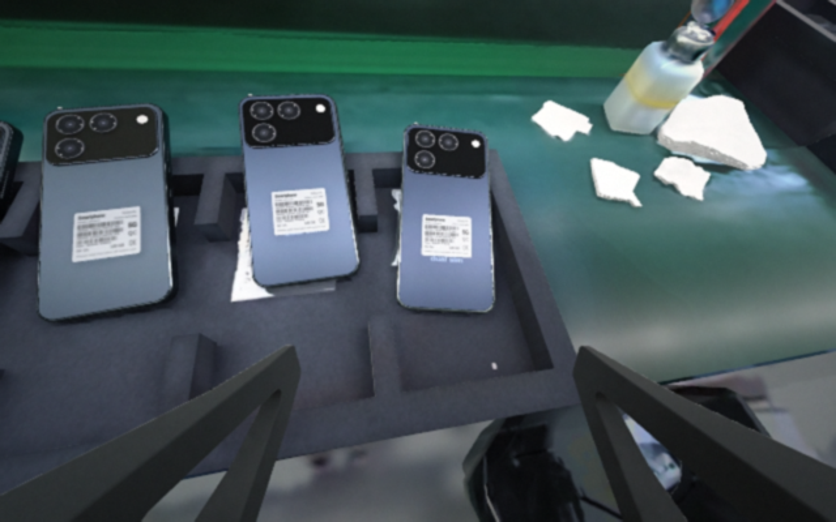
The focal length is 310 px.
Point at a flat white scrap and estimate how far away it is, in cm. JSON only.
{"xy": [550, 114], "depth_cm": 37.9}
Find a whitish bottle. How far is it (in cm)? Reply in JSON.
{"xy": [644, 99], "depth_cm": 34.5}
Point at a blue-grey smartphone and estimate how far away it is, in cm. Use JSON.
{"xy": [290, 221], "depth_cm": 23.5}
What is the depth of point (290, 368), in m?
0.106
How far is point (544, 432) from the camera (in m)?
0.499
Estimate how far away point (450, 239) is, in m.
0.246
